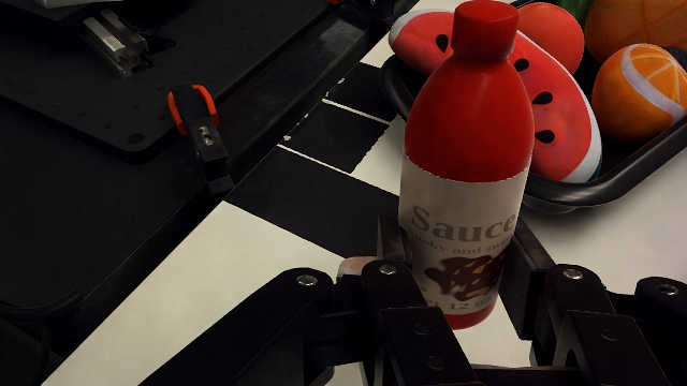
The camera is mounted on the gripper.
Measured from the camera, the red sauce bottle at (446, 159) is 13cm away.
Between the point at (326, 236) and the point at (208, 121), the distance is 12cm.
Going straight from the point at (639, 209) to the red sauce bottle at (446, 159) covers 19cm.
